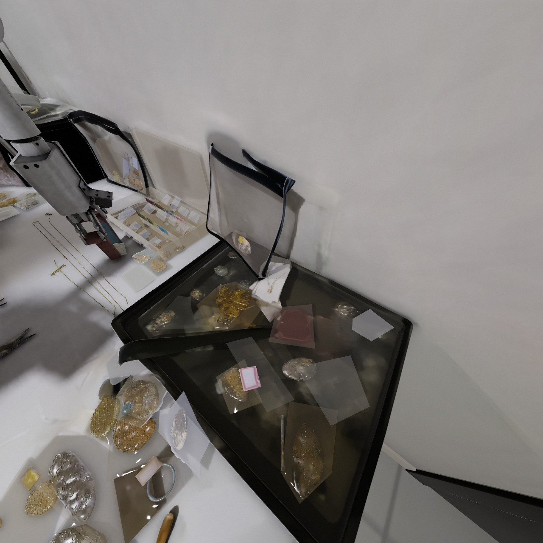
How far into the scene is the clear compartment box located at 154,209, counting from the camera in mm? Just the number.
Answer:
517
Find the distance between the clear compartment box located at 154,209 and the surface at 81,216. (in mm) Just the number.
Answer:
198
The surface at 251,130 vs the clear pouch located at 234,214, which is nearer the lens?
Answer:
surface at 251,130
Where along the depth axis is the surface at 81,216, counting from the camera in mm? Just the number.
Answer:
332
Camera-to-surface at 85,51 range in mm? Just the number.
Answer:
401
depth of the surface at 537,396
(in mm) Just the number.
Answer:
271
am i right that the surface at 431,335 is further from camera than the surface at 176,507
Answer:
Yes.
